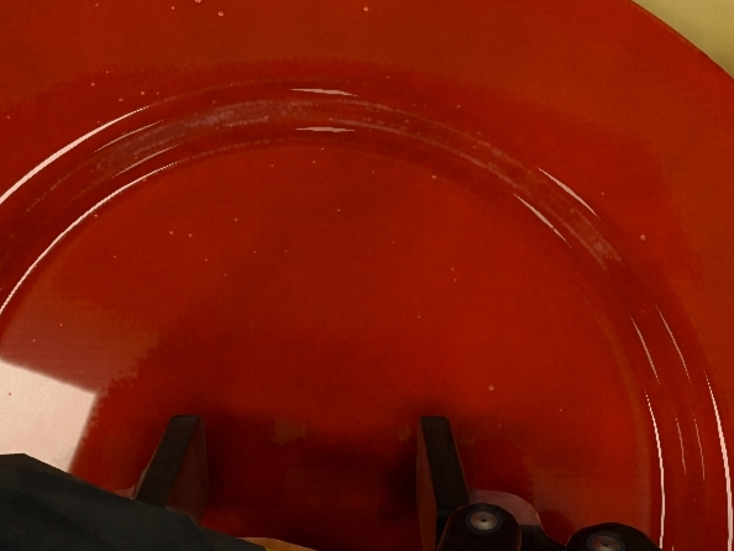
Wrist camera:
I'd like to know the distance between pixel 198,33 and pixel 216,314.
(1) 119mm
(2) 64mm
2

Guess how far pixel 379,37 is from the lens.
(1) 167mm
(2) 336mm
1

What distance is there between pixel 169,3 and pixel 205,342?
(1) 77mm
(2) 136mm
1

